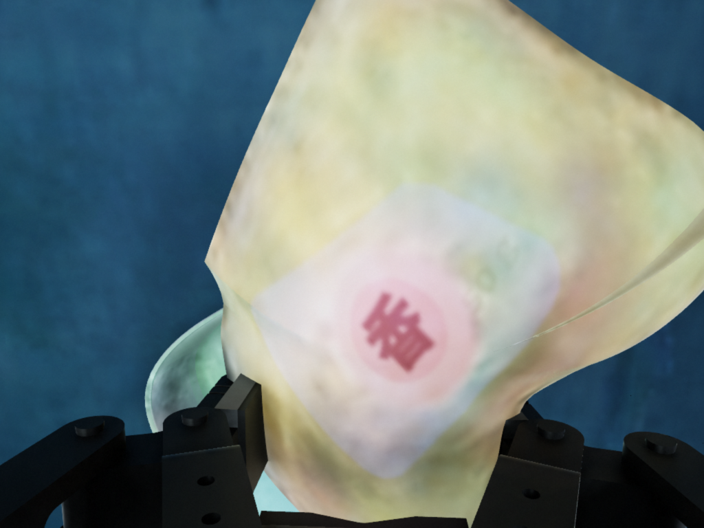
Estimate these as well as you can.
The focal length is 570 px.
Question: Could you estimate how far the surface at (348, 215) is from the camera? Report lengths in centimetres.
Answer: Roughly 11.1 centimetres.

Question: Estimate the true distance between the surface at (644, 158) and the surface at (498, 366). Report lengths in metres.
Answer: It's about 0.051 metres.

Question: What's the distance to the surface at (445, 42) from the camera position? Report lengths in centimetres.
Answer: 11.2 centimetres from the camera.

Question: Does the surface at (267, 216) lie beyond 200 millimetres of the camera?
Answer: No.

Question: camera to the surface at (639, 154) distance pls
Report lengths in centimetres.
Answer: 11.4 centimetres from the camera.

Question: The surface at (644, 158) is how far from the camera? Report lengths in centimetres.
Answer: The camera is 11.4 centimetres from the surface at (644, 158).

